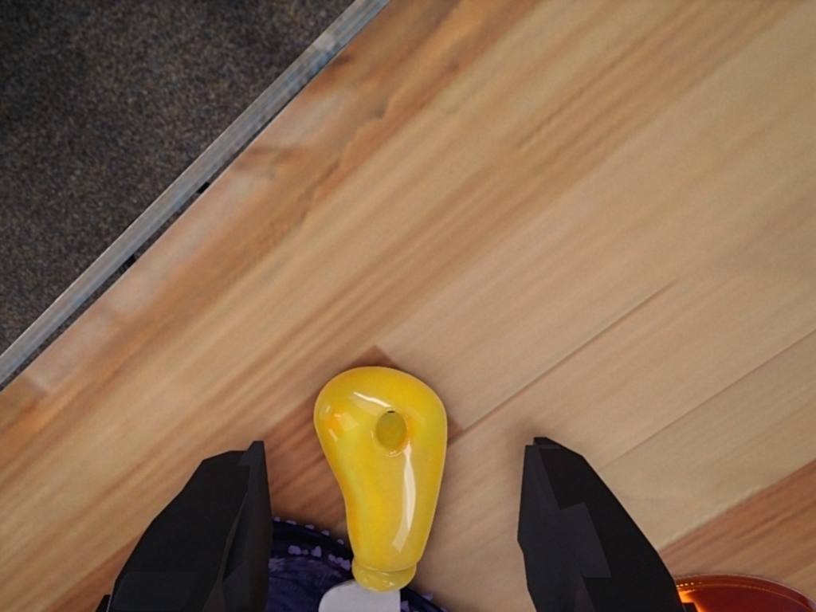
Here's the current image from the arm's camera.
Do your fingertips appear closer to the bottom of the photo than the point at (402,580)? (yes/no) No.
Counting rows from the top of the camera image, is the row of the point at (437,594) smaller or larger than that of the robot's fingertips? The row number is larger for the point at (437,594).
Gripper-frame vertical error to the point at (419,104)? The gripper should go 7.4 cm up.
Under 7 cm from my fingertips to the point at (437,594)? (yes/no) Yes.
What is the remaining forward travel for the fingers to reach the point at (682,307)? Approx. 1.6 cm.
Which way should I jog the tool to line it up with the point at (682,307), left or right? I'm going with right.
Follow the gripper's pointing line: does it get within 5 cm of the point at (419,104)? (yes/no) No.
